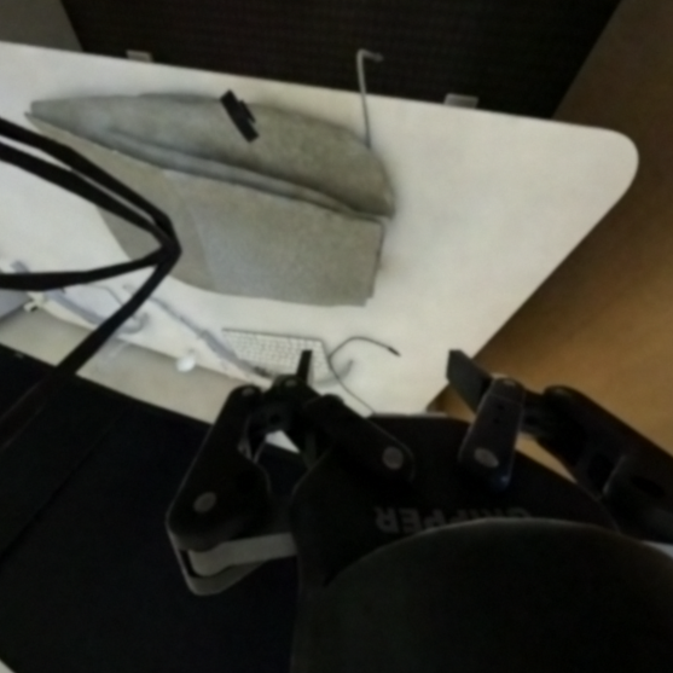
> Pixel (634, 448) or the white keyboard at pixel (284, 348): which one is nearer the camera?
pixel (634, 448)
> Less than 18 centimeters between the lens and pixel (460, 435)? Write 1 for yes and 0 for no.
1
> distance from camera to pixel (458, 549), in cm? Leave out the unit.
3.5
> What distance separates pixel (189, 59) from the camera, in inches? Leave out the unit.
30.4
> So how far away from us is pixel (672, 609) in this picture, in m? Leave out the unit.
0.030
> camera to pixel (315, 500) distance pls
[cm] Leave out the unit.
6.6
